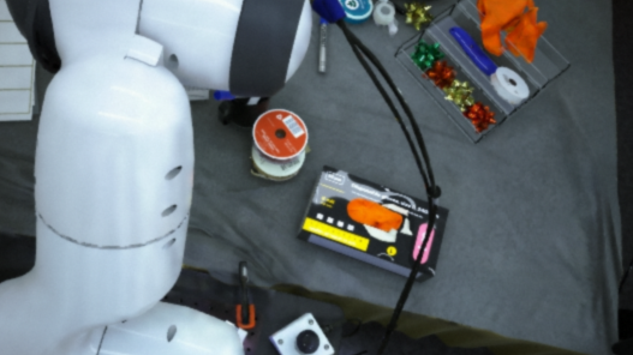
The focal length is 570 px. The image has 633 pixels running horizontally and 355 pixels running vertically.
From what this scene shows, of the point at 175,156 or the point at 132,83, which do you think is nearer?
the point at 132,83

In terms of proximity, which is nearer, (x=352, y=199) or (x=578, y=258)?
(x=352, y=199)

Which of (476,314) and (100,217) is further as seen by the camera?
(476,314)

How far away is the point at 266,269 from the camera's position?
99.9 cm

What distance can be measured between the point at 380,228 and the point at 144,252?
65.0cm

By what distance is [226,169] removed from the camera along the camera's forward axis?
1064mm

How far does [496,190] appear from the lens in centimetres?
114.5

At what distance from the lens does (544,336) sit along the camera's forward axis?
3.429 ft

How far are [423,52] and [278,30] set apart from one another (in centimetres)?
85.7

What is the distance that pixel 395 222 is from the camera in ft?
3.349

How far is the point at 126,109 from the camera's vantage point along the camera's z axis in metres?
0.343

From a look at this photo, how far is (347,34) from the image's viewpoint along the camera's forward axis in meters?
0.421

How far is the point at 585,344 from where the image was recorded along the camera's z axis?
1.053m

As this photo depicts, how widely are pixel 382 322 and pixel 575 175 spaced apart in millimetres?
501

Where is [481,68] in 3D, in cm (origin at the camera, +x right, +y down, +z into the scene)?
(33.9, -22.4, 119.3)

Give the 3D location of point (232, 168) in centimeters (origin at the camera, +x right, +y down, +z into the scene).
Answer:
(-15.7, -1.7, 106.8)

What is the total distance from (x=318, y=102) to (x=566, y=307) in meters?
0.606
